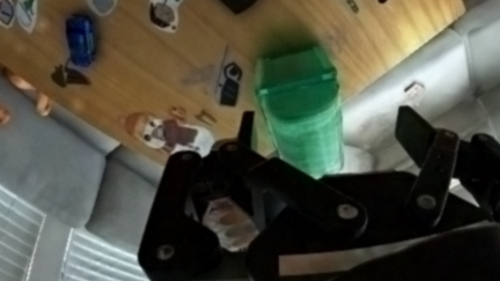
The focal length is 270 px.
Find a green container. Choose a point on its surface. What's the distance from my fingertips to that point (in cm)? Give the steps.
Where the fingertips would meet: at (325, 114), depth ≈ 16.9 cm
Green container: at (316, 137), depth ≈ 26.1 cm
Ahead = object depth - fingertip depth = 26.1 - 16.9 = 9.2 cm
Right of the fingertips ≈ 0.7 cm
Down from the fingertips ≈ 2.4 cm
Distance = sqrt(ahead^2 + right^2 + down^2) = sqrt(9.2^2 + 0.7^2 + 2.4^2) = 9.5 cm
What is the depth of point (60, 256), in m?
0.81
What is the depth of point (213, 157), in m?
0.11
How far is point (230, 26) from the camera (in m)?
0.28
